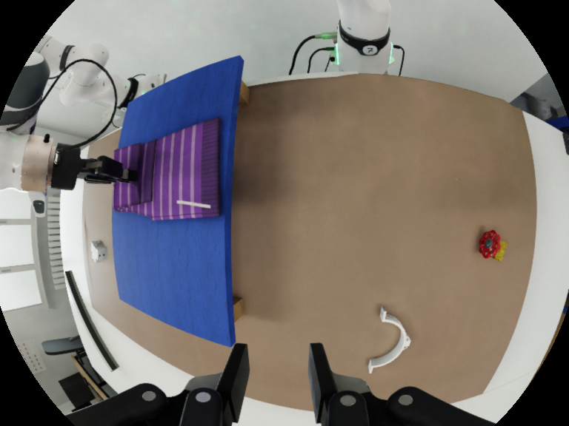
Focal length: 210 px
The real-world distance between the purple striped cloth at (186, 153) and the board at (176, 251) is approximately 17.2cm.
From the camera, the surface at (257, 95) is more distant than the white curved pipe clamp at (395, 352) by 9.5cm.
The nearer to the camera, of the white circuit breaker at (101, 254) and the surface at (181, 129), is the surface at (181, 129).
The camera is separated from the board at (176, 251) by 32.8cm.
